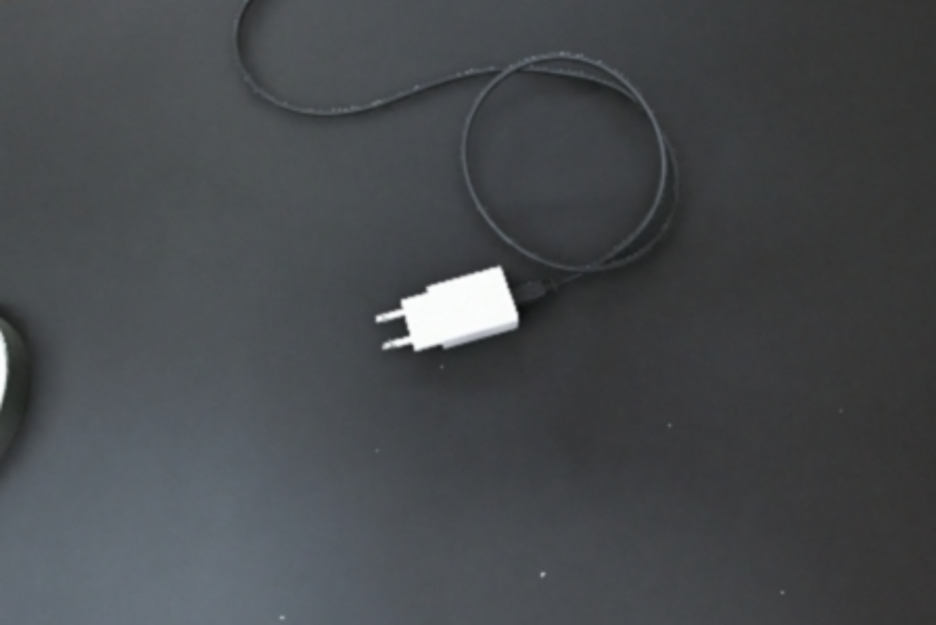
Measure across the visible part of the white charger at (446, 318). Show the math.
True size ≈ 3.9 cm
Edge pixels: (437, 284), (453, 344)
Apparent size = √((453 - 437)² + (344 - 284)²) = 62 px
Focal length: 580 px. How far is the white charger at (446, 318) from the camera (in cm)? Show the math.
Distance = focal length × true size / apparent size = 580 × 3.9 / 62 = 36.5 cm
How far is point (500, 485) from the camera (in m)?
0.34
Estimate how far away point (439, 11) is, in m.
0.48
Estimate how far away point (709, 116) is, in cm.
41.9
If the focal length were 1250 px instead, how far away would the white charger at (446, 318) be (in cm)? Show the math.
Distance = focal length × true size / apparent size = 1250 × 3.9 / 62 = 78.6 cm
